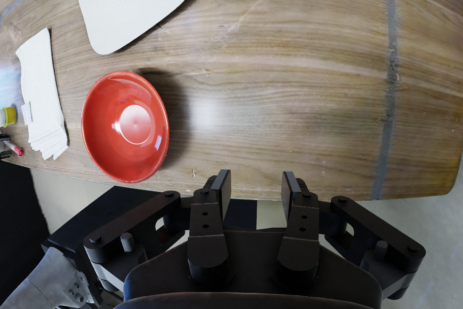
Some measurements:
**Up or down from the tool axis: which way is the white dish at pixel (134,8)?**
In the tool frame, the vertical direction toward the white dish at pixel (134,8) is up.

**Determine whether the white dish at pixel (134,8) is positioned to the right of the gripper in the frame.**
Nope

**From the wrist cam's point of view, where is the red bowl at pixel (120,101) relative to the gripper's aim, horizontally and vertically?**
You'd go 0.226 m left and 0.063 m up.

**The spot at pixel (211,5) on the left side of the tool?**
Yep

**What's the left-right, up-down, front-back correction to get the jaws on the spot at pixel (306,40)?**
Go 0.070 m right, 0.145 m up and 0.181 m forward.

